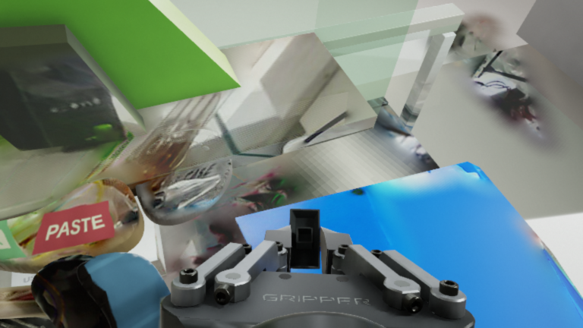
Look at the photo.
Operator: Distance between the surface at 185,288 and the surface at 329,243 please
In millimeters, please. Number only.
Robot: 84
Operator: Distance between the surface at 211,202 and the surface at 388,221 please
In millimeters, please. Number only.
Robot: 180
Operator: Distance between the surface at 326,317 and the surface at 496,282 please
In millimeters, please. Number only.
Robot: 347
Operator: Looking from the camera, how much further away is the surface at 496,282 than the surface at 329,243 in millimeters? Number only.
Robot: 190
